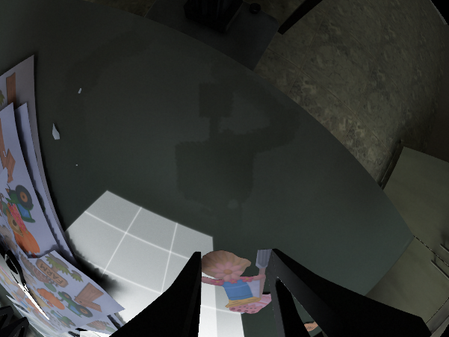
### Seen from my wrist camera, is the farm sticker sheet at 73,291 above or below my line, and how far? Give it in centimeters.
down 9.6 cm

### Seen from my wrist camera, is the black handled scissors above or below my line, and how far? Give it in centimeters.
down 9.3 cm

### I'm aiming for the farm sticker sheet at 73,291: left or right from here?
left

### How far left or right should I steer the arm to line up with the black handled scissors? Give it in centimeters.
left 25.9 cm

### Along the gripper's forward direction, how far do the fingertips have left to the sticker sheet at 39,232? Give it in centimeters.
2.5 cm

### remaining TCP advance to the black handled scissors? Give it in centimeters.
1.2 cm

